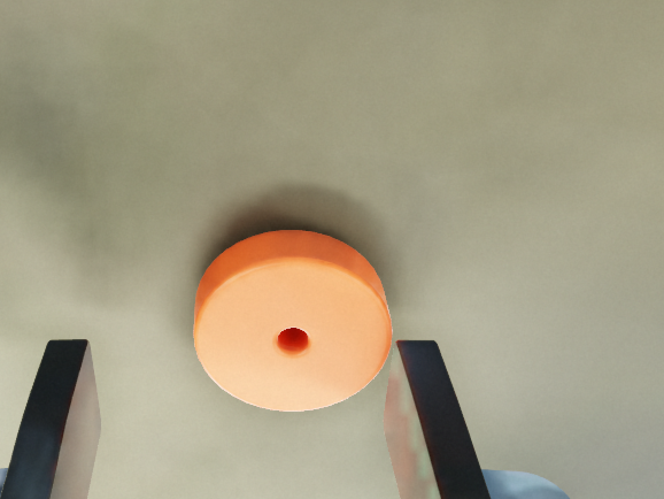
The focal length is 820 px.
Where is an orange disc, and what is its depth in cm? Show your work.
Location: (313, 342)
Edge pixels: (194, 320), (390, 320)
Size in the image = 390 - 194 = 196 px
Actual size ~ 3.3 cm
Distance from the camera = focal length * actual size / size in the image = 820 * 3.3 / 196 = 13.8 cm
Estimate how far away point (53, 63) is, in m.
0.12
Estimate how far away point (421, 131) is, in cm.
13.1
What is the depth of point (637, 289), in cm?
14.9
